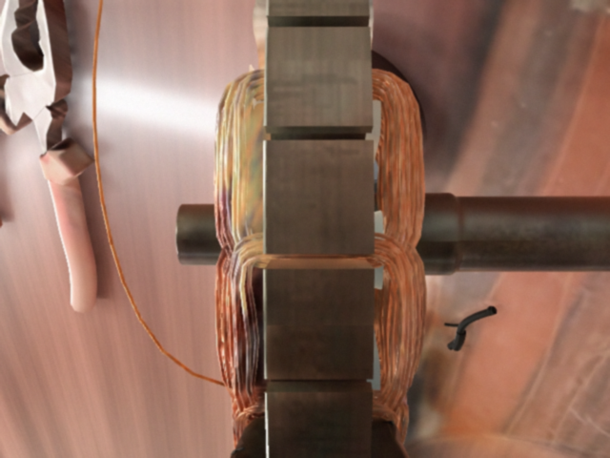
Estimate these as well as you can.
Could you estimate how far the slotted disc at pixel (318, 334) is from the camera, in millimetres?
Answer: 78 mm
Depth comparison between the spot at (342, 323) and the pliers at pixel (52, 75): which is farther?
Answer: the pliers at pixel (52, 75)
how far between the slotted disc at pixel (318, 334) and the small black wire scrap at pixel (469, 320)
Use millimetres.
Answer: 202 mm
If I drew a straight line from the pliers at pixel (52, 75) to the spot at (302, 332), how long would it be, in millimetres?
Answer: 256 mm
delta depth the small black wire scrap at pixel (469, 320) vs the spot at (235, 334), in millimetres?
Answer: 178 mm
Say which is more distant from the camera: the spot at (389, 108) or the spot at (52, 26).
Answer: the spot at (52, 26)
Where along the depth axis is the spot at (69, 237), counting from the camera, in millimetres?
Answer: 368 mm
